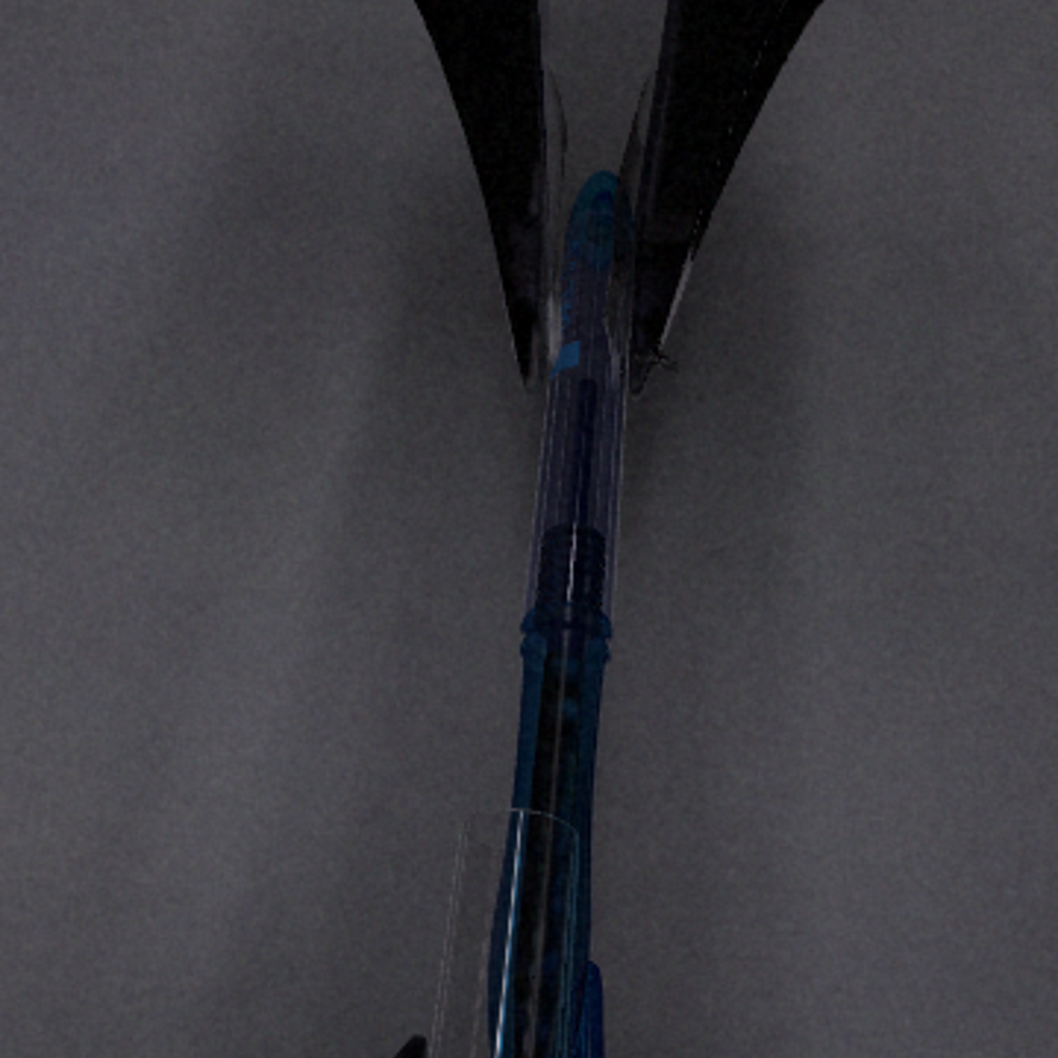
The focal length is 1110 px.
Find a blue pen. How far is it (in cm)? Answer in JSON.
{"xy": [580, 421], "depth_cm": 13.7}
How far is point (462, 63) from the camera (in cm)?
13.7
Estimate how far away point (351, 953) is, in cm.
15.6
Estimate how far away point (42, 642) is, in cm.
18.3
